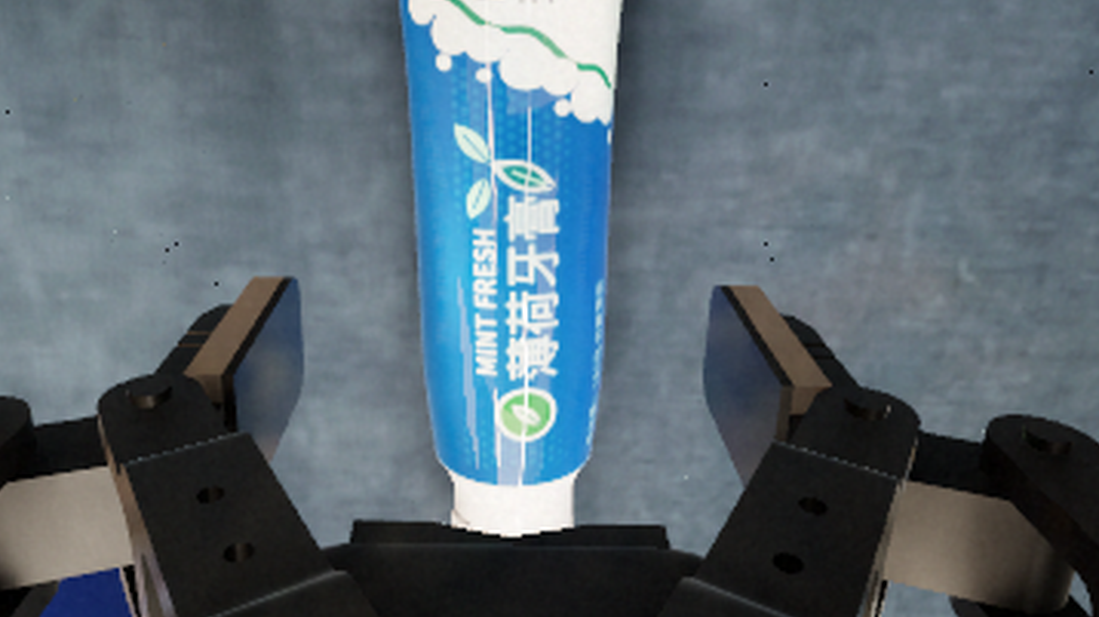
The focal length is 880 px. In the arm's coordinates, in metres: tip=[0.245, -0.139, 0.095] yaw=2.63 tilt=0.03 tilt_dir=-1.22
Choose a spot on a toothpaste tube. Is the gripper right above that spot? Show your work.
Toothpaste tube: pixel (511, 419)
Where the gripper would land: (506, 274)
Error right in the picture ≈ 0.002 m
Error up in the picture ≈ -0.031 m
Picture right, in the arm's axes = (cos(yaw), sin(yaw)) = (cos(2.63), sin(2.63)) = (-0.872, 0.490)
Picture up, in the arm's axes = (-sin(yaw), cos(yaw)) = (-0.490, -0.872)
Move = error right × picture right + error up × picture up = 0.002 × (-0.872, 0.490) + (-0.031) × (-0.490, -0.872) = (0.013, 0.028) m
New position = tip + move = (0.245, -0.139) + (0.013, 0.028) = (0.258, -0.111) m
Length of the move = √(0.013² + 0.028²) = 0.031 m
Lined up (within 0.02 m)? 0.031 ≥ 0.02, so no
